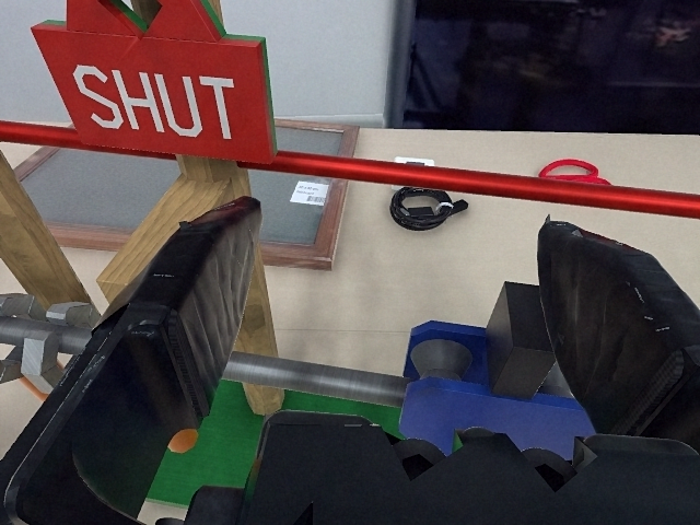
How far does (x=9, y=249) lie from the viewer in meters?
0.213

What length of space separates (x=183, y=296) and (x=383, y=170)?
10.7 centimetres

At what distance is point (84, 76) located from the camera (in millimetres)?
128

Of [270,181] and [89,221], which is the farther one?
[270,181]

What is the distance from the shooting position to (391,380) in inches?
6.12

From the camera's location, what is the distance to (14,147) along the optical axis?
1.835 feet

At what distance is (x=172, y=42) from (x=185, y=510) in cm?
26.2

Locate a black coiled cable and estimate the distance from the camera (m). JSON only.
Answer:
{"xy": [421, 218], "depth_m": 0.450}

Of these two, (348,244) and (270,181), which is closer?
(348,244)

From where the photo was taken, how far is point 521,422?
0.440 ft

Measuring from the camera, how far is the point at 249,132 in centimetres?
13.2

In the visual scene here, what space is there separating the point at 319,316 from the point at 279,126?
1.061 ft

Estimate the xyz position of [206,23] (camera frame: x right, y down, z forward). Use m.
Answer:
(-0.038, -0.062, 0.112)

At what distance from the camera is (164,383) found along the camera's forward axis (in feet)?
0.232

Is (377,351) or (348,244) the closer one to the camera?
(377,351)

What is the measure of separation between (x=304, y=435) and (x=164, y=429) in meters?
0.054

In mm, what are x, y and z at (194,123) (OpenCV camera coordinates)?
(-48, -43, 133)

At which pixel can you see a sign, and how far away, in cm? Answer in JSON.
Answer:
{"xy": [213, 70], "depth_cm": 12.0}

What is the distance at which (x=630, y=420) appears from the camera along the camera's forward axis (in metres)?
0.073
